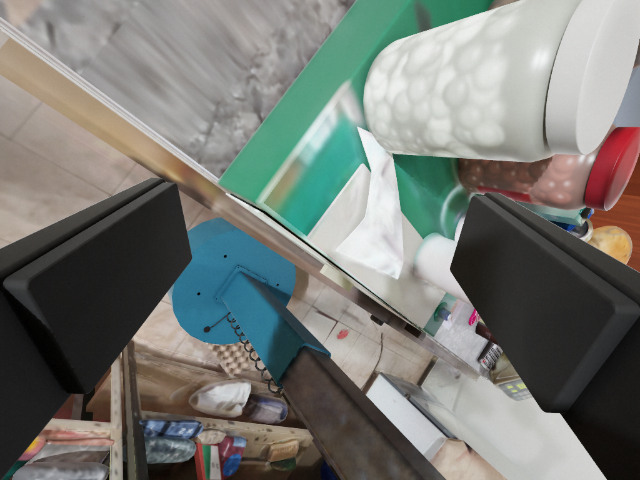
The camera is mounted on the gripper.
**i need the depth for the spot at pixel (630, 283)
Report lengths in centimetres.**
3.8 centimeters

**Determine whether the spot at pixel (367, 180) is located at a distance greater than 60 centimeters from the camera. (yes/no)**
no

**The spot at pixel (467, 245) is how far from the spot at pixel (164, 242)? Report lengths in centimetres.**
7.3 centimeters

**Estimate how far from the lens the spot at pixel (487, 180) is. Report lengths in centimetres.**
32.8 centimeters

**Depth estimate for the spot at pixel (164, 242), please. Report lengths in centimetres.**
6.6 centimeters

